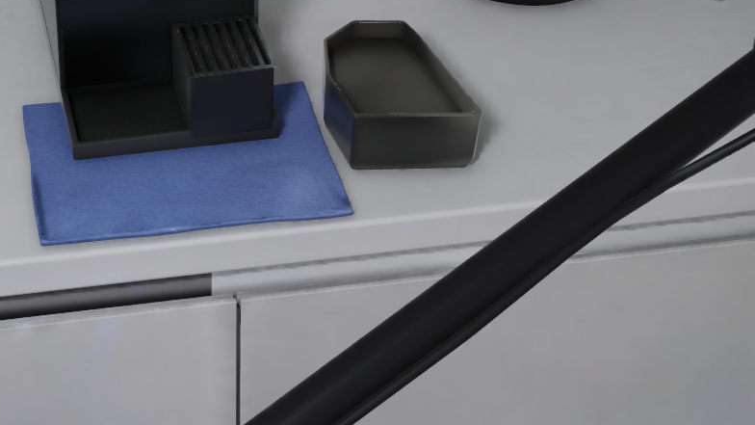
### What's the camera depth reading for the dark grey tray near column 385, row 97? Reply in plain English.
Looks like 5 ft.

